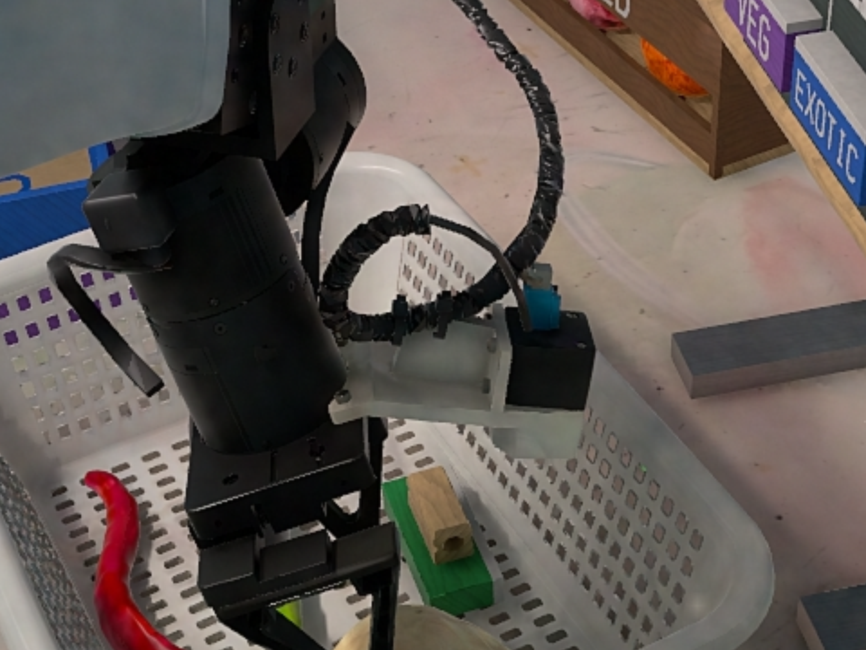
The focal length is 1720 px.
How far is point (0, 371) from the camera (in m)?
0.803
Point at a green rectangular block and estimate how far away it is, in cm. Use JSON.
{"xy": [441, 529], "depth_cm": 74.7}
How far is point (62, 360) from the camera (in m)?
0.818
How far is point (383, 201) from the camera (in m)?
0.854
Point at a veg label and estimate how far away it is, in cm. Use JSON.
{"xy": [765, 0], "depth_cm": 72.8}
